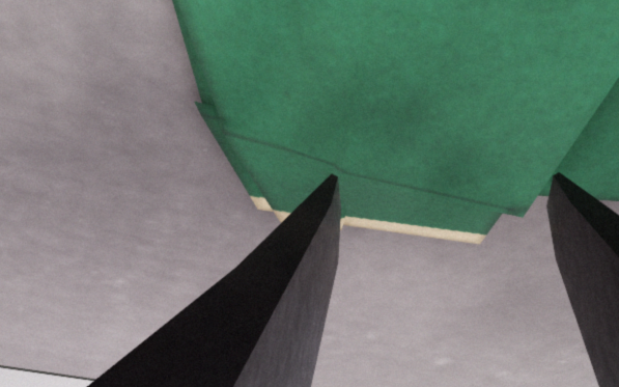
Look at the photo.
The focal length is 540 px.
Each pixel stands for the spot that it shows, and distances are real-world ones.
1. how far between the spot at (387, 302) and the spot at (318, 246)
about 29.0 centimeters
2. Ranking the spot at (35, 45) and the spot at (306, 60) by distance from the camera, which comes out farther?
the spot at (35, 45)
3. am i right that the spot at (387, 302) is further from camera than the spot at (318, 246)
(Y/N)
Y
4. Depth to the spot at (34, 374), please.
about 55.3 centimeters
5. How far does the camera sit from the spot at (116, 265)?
about 36.6 centimeters
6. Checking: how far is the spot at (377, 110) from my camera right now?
about 18.6 centimeters
